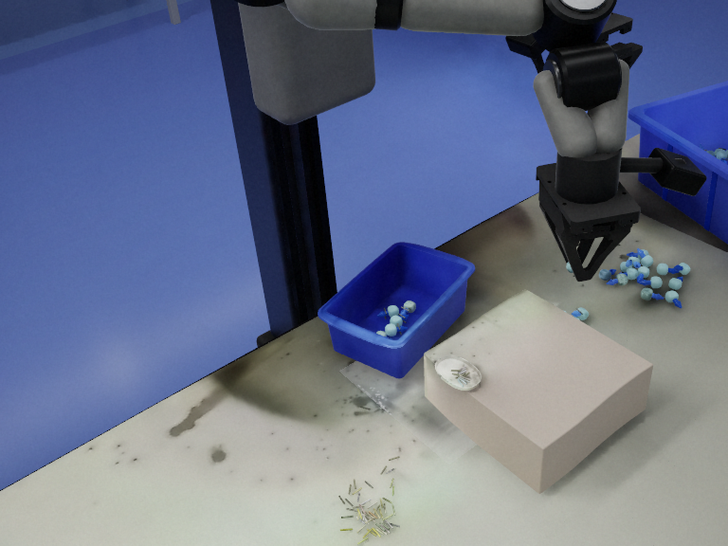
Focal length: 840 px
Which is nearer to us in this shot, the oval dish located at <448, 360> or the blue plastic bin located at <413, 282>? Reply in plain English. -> Between the oval dish located at <448, 360> and the blue plastic bin located at <413, 282>, the one that comes first in depth is the oval dish.
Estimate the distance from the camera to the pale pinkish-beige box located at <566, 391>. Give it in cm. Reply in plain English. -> From where the picture was taken, the pale pinkish-beige box located at <566, 391> is about 72 centimeters away.
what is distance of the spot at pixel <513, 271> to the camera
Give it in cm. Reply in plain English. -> As far as I can tell, the spot at pixel <513, 271> is 95 centimeters from the camera.
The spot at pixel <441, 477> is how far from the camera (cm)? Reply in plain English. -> The estimated depth of the spot at pixel <441, 477> from the camera is 73 centimeters.
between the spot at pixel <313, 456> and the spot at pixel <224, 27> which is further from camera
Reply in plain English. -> When the spot at pixel <313, 456> and the spot at pixel <224, 27> are compared by camera distance, the farther is the spot at pixel <224, 27>.
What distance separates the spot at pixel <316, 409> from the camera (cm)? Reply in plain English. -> The spot at pixel <316, 409> appears at a camera distance of 80 centimeters.
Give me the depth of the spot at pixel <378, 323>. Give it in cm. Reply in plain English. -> The camera sees the spot at pixel <378, 323> at a depth of 89 centimeters.
